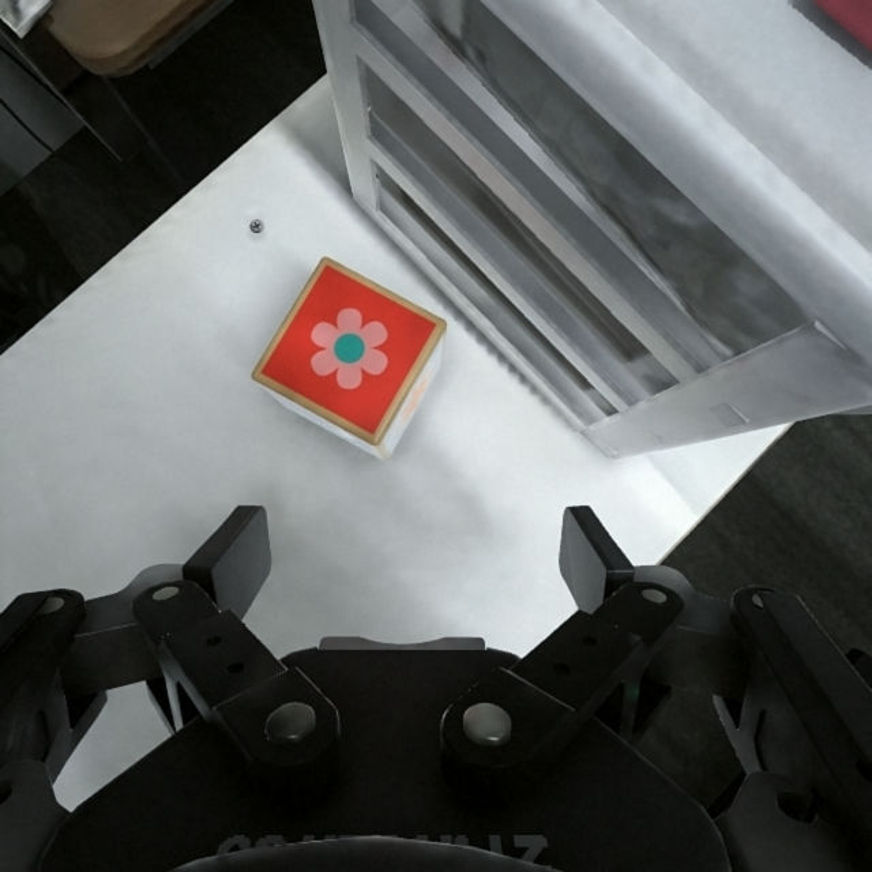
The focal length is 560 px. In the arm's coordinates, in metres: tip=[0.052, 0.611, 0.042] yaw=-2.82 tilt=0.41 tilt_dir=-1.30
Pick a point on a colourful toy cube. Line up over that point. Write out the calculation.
Colourful toy cube: at (371, 339)
Going straight down, the gripper lands at: (418, 507)
Error right in the image ≈ -0.019 m
Error up in the image ≈ 0.066 m
Image right, in the arm's axes = (cos(yaw), sin(yaw)) = (cos(-2.82), sin(-2.82)) = (-0.949, -0.316)
Image up, in the arm's axes = (-sin(yaw), cos(yaw)) = (0.316, -0.949)
Move = error right × image right + error up × image up = -0.019 × (-0.949, -0.316) + 0.066 × (0.316, -0.949) = (0.039, -0.057) m
Target = tip + move = (0.052, 0.611) + (0.039, -0.057) = (0.091, 0.554) m
Distance to move = √(0.039² + (-0.057)²) = 0.069 m
Lined up before moving (within 0.02 m)? 0.069 ≥ 0.02, so no
